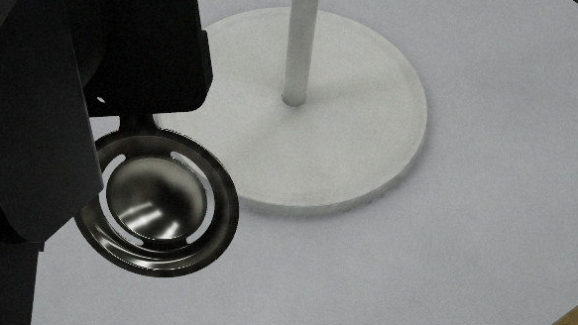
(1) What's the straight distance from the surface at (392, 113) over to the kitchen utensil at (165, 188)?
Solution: Roughly 30.6 cm in a straight line.
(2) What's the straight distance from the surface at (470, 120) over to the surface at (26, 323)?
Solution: Roughly 52.9 cm in a straight line.
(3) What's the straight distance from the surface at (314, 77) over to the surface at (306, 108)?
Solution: Roughly 3.4 cm in a straight line.
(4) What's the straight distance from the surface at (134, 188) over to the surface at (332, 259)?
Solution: Roughly 22.8 cm in a straight line.
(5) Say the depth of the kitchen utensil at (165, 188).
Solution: It's 35.4 cm away.
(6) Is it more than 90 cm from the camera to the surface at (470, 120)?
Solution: No
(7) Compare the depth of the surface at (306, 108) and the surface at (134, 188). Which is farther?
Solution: The surface at (306, 108) is more distant.
